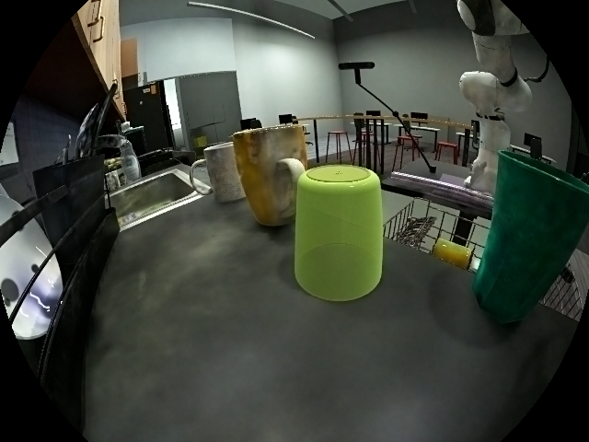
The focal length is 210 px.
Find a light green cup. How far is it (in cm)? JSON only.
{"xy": [337, 238], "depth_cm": 12.5}
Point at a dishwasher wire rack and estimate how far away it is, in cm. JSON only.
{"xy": [420, 237], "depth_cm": 40.3}
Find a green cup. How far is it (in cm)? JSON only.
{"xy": [524, 210], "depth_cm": 6.4}
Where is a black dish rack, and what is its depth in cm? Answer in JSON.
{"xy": [86, 282], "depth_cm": 13.1}
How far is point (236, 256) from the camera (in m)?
0.21
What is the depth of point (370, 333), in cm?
11.5
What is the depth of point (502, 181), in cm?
8.2
